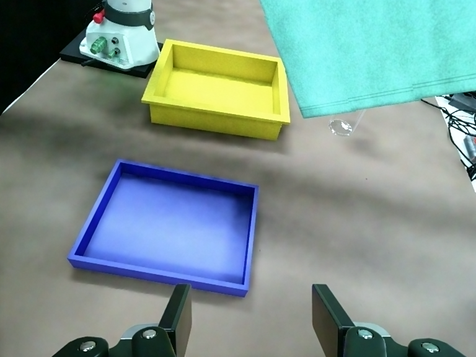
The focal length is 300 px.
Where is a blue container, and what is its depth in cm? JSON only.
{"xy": [197, 221], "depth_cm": 60.8}
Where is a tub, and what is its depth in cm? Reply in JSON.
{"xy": [244, 95], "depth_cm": 88.7}
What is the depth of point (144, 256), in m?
0.55
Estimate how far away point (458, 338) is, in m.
0.55
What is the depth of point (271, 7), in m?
0.37
